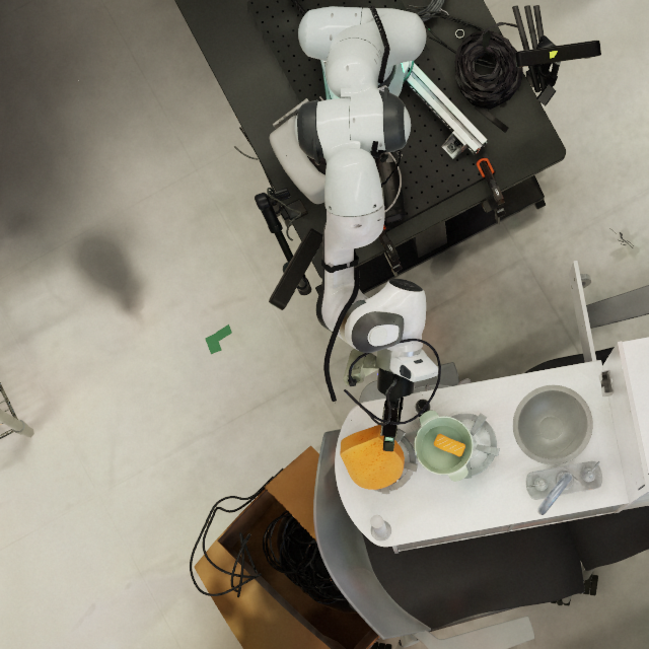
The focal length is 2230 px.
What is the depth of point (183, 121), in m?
5.657
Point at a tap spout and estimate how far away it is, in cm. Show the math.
Position in the image: (547, 500)
Opposite edges: (539, 514), (570, 473)
Size in the image = √((570 - 539)² + (514 - 473)²) = 51 px
Real size ≈ 10.2 cm
Depth = focal length · real size / size in the image = 2230 · 10.2 / 51 = 446.0 cm
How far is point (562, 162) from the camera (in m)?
5.576
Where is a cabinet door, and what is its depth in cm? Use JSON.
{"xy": [584, 332], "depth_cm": 475.9}
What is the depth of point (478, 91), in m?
4.814
